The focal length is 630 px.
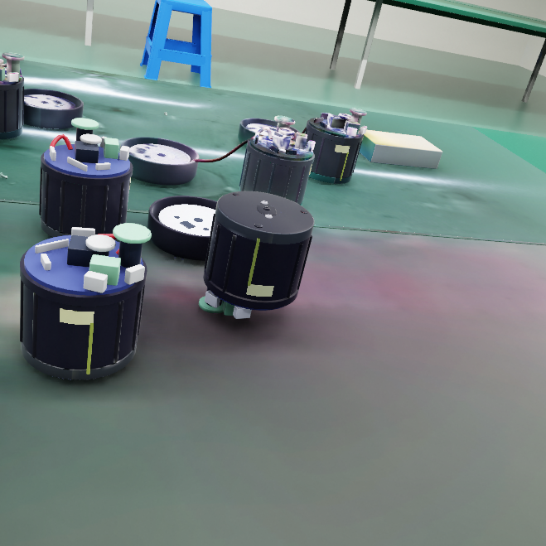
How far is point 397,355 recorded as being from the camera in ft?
1.225

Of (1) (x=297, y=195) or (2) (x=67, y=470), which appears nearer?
(2) (x=67, y=470)

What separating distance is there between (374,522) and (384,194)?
0.408 metres

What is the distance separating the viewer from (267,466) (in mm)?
275

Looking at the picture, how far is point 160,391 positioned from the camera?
30.4cm

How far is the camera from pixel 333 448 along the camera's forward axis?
293mm

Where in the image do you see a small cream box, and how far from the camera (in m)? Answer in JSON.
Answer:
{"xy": [404, 149], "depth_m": 0.707}

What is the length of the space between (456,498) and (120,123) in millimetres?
507

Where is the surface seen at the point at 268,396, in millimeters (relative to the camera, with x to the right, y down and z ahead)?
(-2, 62, 317)

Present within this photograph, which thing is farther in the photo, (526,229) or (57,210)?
(526,229)

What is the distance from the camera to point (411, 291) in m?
0.449

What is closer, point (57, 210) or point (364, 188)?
point (57, 210)

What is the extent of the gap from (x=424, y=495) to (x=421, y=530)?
2.1 centimetres

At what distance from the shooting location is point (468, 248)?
54.2 centimetres

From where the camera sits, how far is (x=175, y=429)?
28.4cm

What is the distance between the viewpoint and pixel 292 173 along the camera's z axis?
0.503m

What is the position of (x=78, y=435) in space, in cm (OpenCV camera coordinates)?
(-8.3, 7.0, 27.0)

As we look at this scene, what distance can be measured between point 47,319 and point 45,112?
355 mm
